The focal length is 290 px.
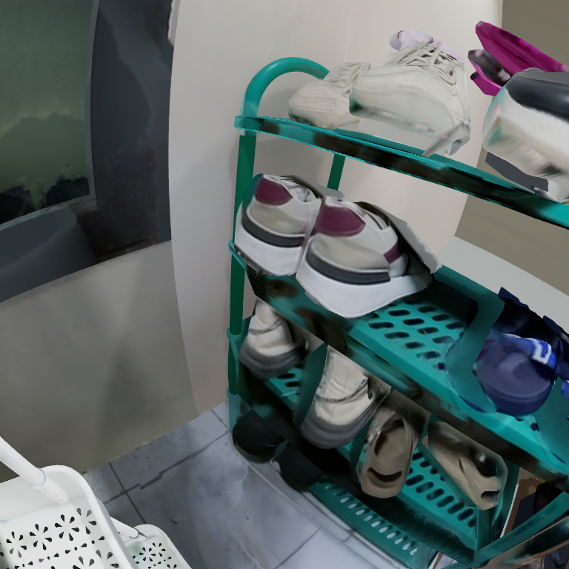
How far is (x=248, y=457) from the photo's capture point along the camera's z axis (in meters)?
0.462

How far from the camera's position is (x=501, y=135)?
0.116 meters

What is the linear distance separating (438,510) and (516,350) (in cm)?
25.5

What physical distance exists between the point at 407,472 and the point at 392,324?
0.197 m

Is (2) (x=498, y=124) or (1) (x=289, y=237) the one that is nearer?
(2) (x=498, y=124)

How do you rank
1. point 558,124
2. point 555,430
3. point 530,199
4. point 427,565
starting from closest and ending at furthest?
point 558,124, point 530,199, point 555,430, point 427,565

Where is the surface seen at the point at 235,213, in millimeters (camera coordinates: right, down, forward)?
(-67, -98, 386)

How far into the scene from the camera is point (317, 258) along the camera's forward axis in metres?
0.262

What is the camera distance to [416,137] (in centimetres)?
24.2

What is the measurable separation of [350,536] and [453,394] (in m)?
0.350

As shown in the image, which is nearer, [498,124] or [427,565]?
[498,124]

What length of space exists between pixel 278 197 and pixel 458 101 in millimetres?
204

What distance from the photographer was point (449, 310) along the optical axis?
32.2 centimetres

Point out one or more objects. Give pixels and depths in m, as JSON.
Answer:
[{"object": "beige sneaker", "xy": [427, 86], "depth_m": 0.171}, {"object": "maroon white sneaker", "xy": [386, 265], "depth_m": 0.262}]

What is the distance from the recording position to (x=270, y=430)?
1.588ft

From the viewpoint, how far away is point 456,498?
26.2 centimetres

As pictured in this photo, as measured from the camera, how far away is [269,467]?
0.449m

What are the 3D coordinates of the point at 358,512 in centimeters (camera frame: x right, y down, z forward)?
(13.0, 39.9, 38.1)
